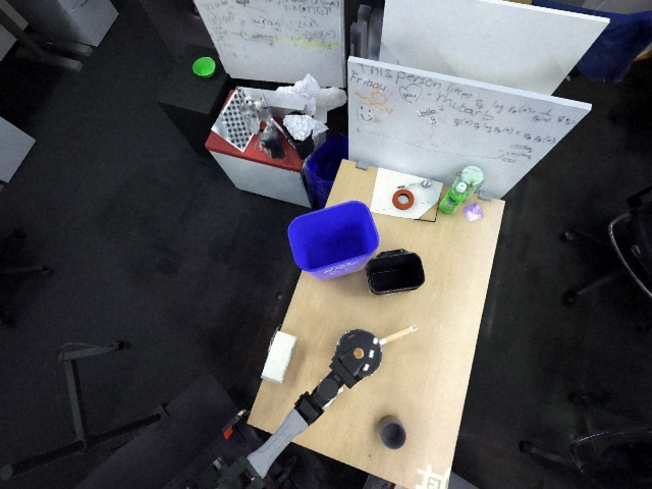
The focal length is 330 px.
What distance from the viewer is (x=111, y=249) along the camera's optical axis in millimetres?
2290

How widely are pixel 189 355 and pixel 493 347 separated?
1823 mm

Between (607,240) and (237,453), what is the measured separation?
2397mm

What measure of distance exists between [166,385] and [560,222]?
2668 millimetres

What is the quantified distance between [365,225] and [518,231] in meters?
1.423

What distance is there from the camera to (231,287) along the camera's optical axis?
84.77 inches

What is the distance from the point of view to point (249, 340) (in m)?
2.047

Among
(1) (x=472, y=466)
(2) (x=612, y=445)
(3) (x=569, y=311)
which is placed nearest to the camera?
(2) (x=612, y=445)

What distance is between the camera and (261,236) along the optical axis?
2.244 meters

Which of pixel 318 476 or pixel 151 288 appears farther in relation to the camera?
pixel 151 288

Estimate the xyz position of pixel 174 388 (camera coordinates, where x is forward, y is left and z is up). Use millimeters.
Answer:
(1992, 908, -865)

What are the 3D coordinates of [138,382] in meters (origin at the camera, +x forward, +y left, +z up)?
(2.017, 1.142, -0.838)

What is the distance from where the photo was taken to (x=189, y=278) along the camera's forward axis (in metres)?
2.190

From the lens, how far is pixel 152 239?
229.0 cm

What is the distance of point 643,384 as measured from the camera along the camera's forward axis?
183.8cm

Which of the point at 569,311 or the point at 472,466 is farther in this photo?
the point at 569,311

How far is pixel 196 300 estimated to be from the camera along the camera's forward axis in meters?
2.145
